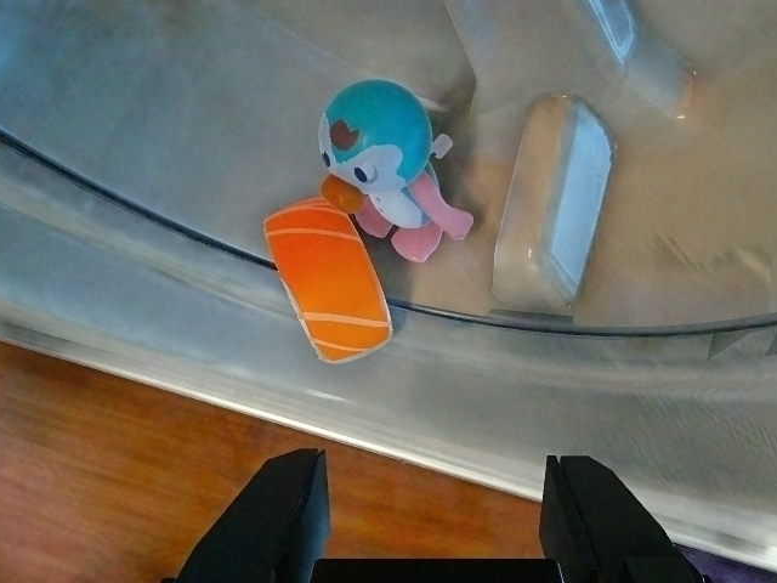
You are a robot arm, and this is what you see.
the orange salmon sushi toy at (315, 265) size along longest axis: 5.8 cm
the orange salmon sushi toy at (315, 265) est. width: 2.8 cm
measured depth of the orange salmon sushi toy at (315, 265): 18.7 cm
